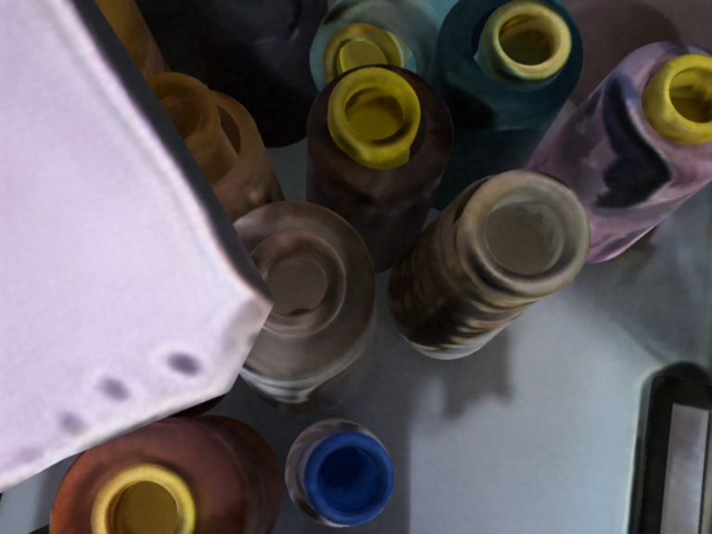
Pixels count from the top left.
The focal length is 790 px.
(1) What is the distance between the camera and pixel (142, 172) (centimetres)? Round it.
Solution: 16
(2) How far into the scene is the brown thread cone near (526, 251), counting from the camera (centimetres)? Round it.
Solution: 23
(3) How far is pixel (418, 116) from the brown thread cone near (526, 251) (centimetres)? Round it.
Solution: 5
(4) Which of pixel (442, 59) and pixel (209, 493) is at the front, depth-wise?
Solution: pixel (209, 493)
